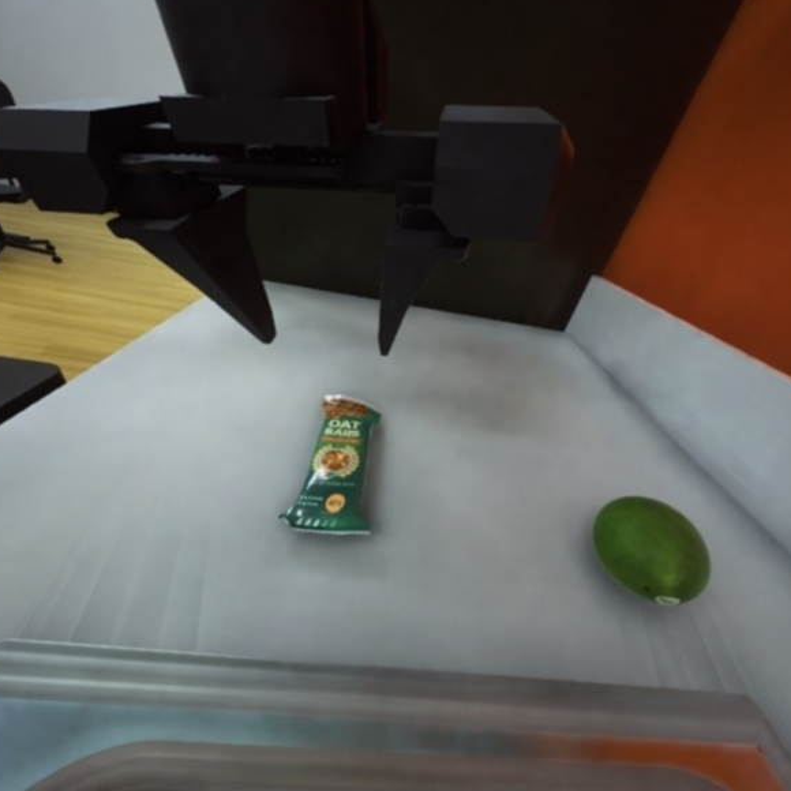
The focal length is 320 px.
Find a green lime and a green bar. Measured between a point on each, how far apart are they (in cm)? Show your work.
Green lime: at (629, 532), depth ≈ 18.7 cm
Green bar: at (333, 453), depth ≈ 22.6 cm
Difference in the image plane ≈ 18.4 cm
Depth difference = 22.6 - 18.7 = 3.9 cm
Straight-line distance = √(difference in the image plane² + depth difference²) = √(18.4² + 3.9²) = 18.8 cm
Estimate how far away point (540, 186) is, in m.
0.09
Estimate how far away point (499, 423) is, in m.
0.33
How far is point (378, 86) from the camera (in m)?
0.12
